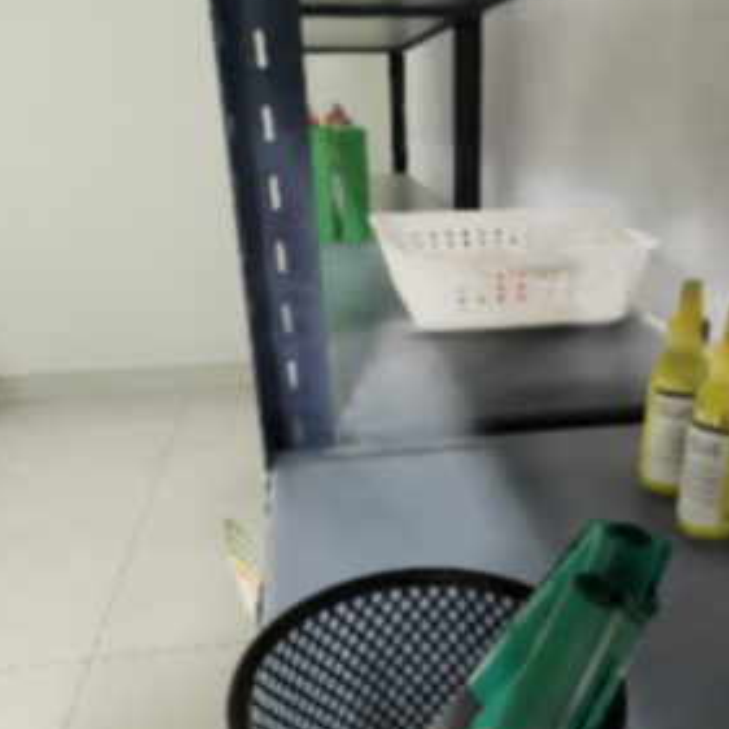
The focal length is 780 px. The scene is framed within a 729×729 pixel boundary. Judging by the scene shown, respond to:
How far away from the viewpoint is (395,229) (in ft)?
3.308

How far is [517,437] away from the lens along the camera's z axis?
1.755 feet

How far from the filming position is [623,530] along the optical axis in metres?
0.137

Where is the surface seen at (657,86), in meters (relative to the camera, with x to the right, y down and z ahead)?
(0.347, -0.315, 0.936)

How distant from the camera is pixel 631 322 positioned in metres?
0.772

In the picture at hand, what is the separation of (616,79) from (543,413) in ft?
2.230

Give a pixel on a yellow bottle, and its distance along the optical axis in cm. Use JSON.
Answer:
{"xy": [709, 439], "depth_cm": 37.0}

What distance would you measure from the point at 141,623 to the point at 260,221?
5.137 feet

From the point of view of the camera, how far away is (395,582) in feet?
0.655

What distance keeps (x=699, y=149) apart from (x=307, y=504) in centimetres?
62.7

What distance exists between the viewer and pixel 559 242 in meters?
1.015

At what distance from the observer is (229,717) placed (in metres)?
0.154

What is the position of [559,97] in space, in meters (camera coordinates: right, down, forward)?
(0.321, -0.416, 1.303)

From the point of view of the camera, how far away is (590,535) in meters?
0.165
